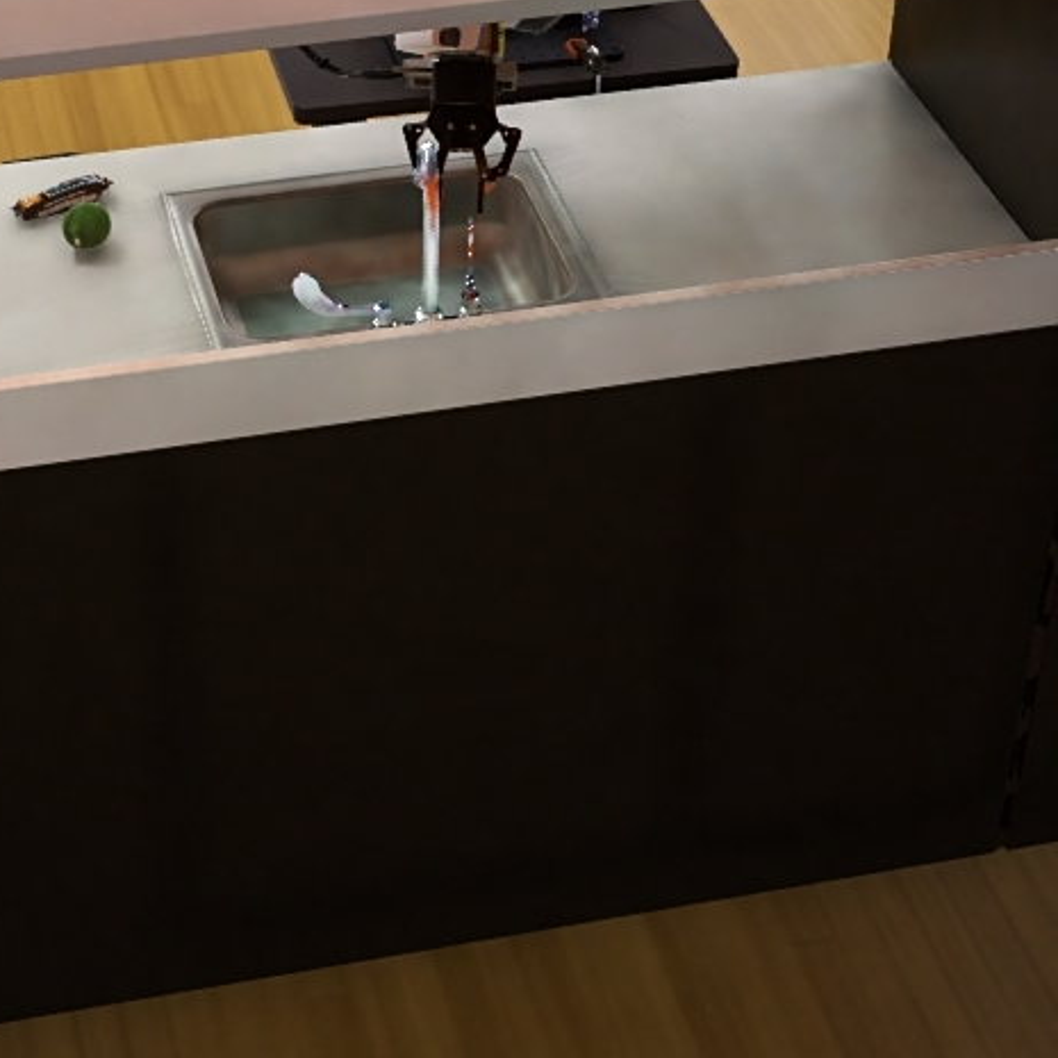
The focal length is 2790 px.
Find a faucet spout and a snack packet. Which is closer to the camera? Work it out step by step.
Faucet spout: at (426, 158), depth ≈ 305.2 cm
Snack packet: at (53, 205), depth ≈ 340.3 cm
Comparison: 305.2 < 340.3
Closer: faucet spout
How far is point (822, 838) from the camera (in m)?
3.614
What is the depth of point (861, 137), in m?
3.549
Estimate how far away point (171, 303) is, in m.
3.249
